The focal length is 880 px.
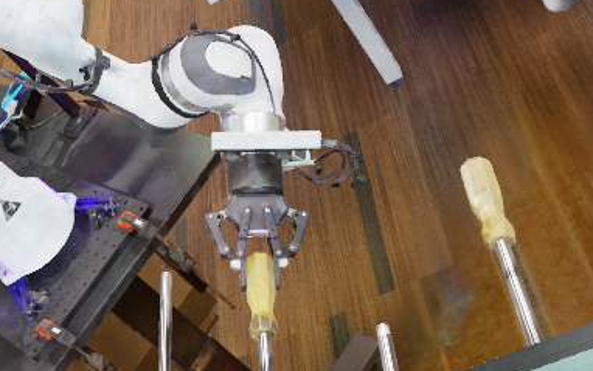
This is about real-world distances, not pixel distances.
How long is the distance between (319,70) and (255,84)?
169.1cm

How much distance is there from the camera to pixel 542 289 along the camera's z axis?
74.67 inches

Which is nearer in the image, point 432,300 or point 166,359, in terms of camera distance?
point 166,359

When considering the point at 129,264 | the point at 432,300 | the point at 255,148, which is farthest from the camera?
the point at 432,300

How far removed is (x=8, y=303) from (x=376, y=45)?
134.5 centimetres

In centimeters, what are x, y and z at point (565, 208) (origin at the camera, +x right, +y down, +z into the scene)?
(59.4, 5.2, 199.8)

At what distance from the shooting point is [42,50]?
39.40 inches

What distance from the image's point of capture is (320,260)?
2292 millimetres

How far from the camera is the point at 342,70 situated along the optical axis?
108.64 inches

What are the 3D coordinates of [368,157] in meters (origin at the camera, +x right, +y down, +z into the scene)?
(0.197, -0.076, 2.444)

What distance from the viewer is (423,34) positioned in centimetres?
265.8

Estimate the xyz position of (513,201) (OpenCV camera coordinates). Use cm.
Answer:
(50.1, 3.7, 208.8)

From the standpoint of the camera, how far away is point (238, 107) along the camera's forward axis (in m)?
1.159

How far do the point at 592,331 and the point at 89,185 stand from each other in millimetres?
994

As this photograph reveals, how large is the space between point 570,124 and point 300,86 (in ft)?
3.109

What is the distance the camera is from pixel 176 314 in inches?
60.58

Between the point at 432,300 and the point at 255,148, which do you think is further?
the point at 432,300

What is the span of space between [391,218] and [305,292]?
0.290 meters

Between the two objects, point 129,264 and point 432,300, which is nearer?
point 129,264

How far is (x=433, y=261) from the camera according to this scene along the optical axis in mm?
2096

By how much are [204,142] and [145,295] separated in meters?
0.280

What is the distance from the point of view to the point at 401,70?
2.607 meters

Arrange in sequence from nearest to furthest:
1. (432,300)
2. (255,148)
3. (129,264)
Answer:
(255,148) < (129,264) < (432,300)
